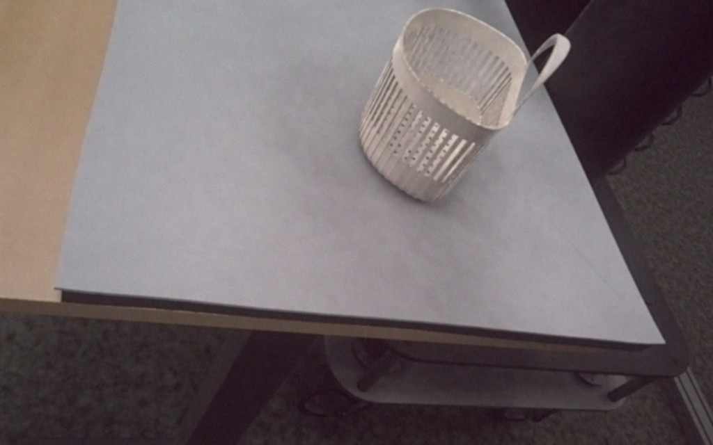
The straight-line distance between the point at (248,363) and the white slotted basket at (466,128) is 34.9 cm.
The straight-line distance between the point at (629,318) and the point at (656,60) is 30.3 cm.
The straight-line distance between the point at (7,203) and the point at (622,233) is 103.0 cm.
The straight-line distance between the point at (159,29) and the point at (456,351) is 53.2 cm.
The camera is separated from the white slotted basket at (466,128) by 45.0 cm.
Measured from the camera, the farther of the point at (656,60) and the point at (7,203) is the point at (656,60).
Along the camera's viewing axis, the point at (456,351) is 79.0 cm out.
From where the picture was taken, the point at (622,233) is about 111.6 cm away.
